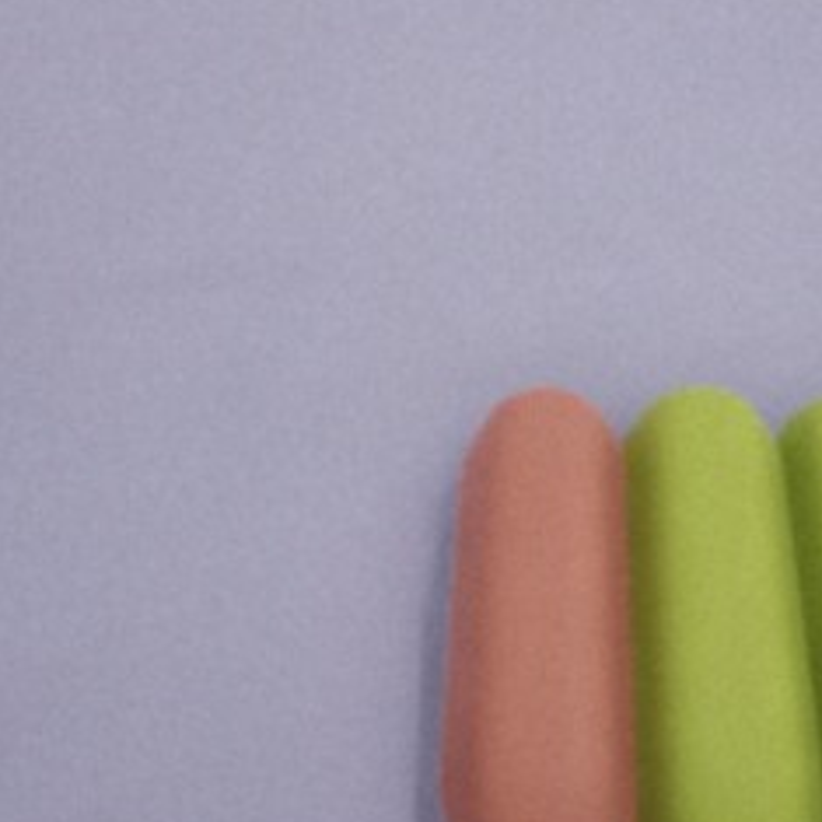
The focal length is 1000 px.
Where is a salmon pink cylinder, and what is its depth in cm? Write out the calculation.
Pixel: (540, 533)
Edges: (447, 643), (633, 643)
Size in the image = 633 - 447 = 186 px
True size ≈ 1.9 cm
Depth = focal length * true size / size in the image = 1000 * 1.9 / 186 = 10.2 cm
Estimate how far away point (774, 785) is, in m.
0.091
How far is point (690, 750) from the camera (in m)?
0.093
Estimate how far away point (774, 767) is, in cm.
9.2
